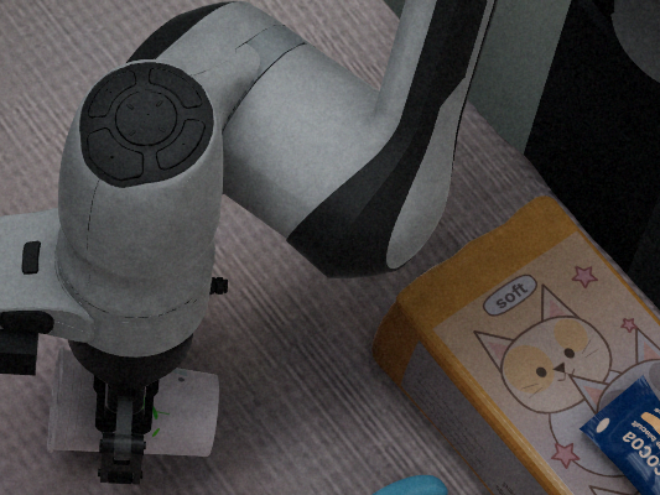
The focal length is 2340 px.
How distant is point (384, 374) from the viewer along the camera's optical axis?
5.087 feet

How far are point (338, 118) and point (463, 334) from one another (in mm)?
284

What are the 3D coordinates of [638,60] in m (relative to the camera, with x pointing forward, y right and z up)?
(1.694, 0.223, 0.136)

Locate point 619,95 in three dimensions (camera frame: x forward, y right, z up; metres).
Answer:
(1.739, 0.215, 0.113)

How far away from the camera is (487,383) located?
1.472m

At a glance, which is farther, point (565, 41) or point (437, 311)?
point (565, 41)

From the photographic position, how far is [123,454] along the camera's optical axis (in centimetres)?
137.2

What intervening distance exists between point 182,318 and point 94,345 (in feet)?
0.181

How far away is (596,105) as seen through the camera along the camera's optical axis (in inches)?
69.95

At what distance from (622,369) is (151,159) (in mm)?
425

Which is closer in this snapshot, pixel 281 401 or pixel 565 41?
pixel 281 401

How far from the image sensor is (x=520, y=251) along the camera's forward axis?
1.524 meters

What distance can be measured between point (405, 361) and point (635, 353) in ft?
0.486

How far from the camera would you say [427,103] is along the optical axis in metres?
1.213

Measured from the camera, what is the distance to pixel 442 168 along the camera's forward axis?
1.256 meters

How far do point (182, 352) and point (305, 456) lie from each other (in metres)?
0.181

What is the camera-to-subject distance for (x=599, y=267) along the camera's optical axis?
1.525 m

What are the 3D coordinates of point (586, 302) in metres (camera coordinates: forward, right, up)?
(1.510, 0.165, -0.036)

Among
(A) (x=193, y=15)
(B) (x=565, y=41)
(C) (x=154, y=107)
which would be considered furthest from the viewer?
(B) (x=565, y=41)

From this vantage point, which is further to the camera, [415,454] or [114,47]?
[114,47]

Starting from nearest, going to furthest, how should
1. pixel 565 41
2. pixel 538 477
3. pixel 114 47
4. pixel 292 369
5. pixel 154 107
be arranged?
pixel 154 107 → pixel 538 477 → pixel 292 369 → pixel 114 47 → pixel 565 41

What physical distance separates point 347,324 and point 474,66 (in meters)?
0.362

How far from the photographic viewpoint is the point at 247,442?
1514 mm
